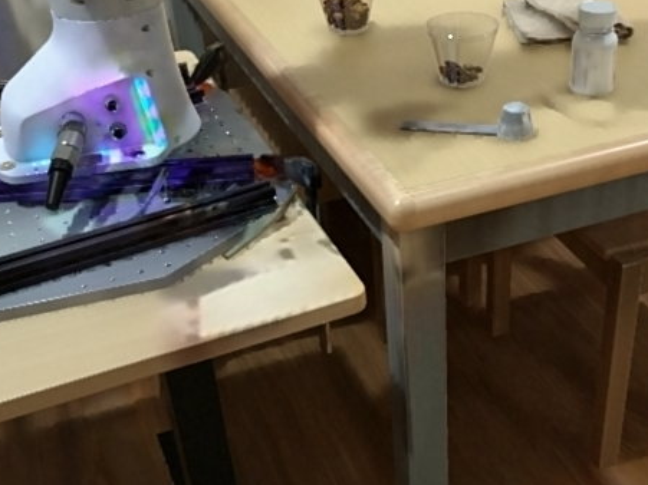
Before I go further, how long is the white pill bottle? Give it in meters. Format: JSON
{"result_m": 0.077}
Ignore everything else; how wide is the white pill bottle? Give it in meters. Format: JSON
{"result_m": 0.048}
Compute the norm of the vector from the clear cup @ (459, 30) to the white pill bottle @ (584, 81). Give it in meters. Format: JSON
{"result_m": 0.174}
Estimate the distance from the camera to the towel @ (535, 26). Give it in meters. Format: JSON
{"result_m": 1.254}
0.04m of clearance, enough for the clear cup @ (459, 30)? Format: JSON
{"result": false}
